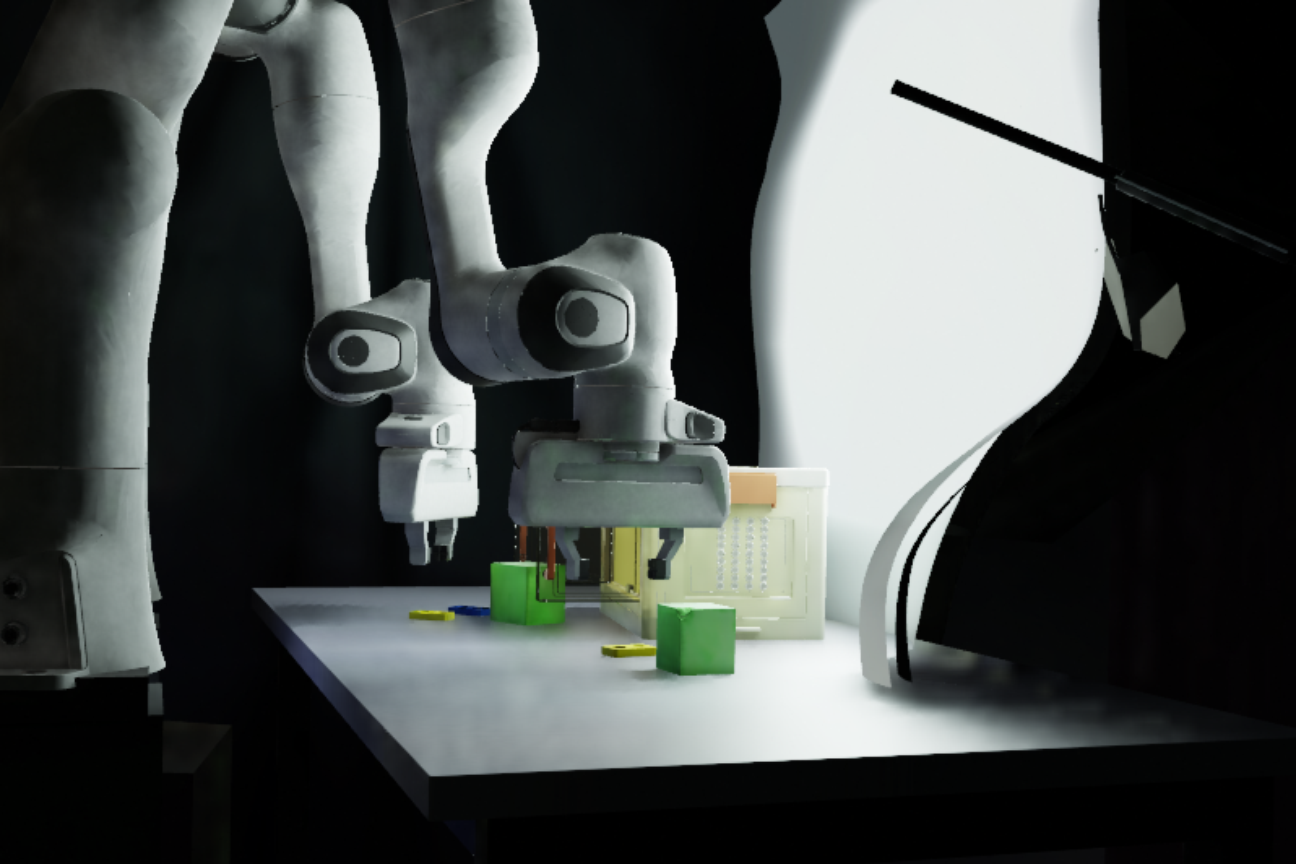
The green cube at (697, 640) lies at roughly 46.5 in from the camera.
The physical width of the green cube at (697, 640) comes out to 2.6 in.
